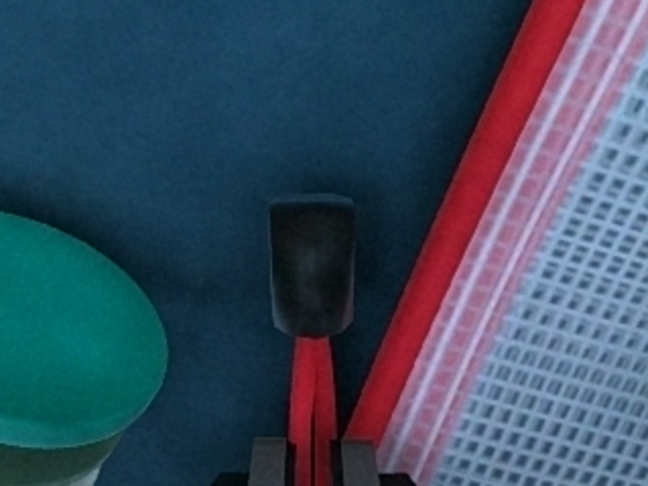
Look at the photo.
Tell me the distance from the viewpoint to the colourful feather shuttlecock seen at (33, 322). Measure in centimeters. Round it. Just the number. 9
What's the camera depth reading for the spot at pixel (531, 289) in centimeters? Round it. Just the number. 11
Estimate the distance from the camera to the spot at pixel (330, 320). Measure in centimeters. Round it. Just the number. 11
